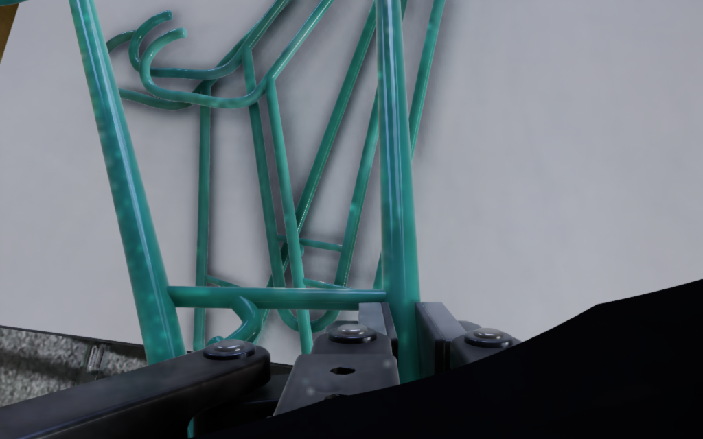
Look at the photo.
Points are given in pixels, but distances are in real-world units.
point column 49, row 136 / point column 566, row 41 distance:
42.8 cm
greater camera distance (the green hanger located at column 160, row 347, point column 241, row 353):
the green hanger located at column 160, row 347
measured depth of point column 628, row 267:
42.8 cm
